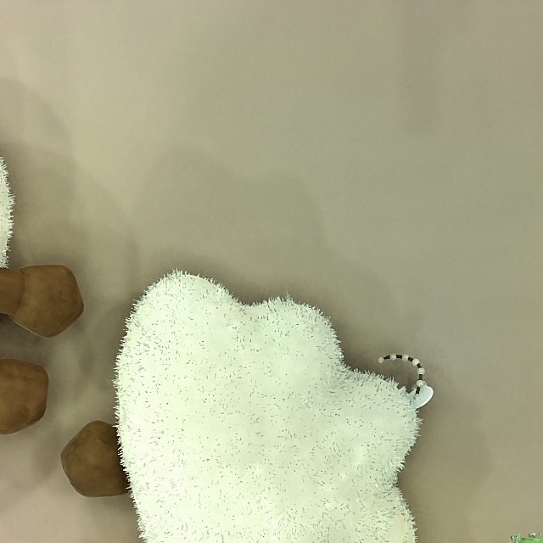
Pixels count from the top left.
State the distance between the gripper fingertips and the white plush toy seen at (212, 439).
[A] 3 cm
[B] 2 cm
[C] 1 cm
[A]
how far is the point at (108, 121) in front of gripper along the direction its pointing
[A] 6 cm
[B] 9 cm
[B]
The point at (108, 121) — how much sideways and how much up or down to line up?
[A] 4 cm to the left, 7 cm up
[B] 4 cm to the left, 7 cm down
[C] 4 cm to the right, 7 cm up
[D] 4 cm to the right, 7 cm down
[A]
